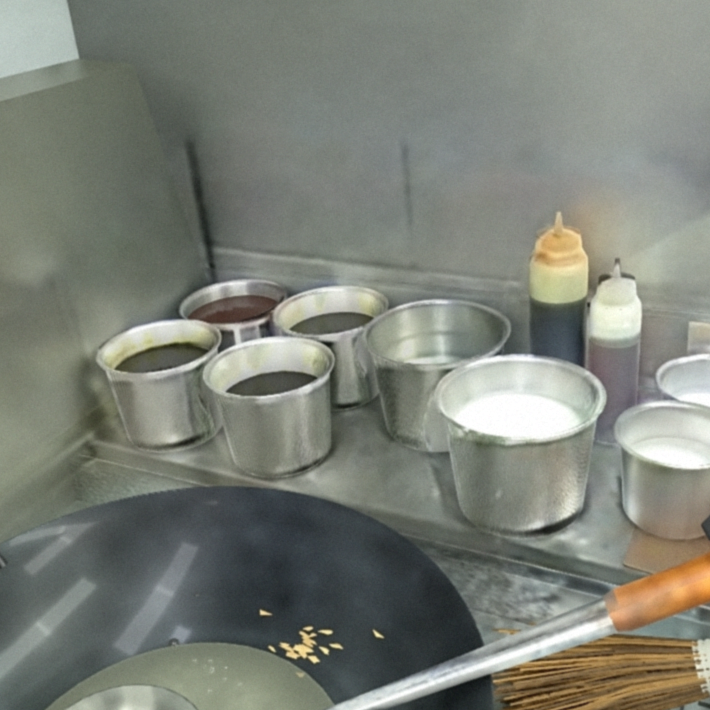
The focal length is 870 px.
The distance between the camera and pixel (420, 459) comes out to 1046 mm.
Between pixel (356, 481) and the dark sauce canister located at (148, 356), the distance is 344 mm.
Seen from the camera, the dark sauce canister located at (148, 356) lies at a depth of 1164 mm.
The camera sees the ladle located at (640, 595) at a depth of 524 mm.
Depth comparison of the metal seasoning tub located at (688, 437) and pixel (197, 377): the farther is pixel (197, 377).
Pixel (544, 24) lies at roughly 997 mm from the camera.
From the viewpoint of this photo, pixel (707, 131) is 969 mm away.
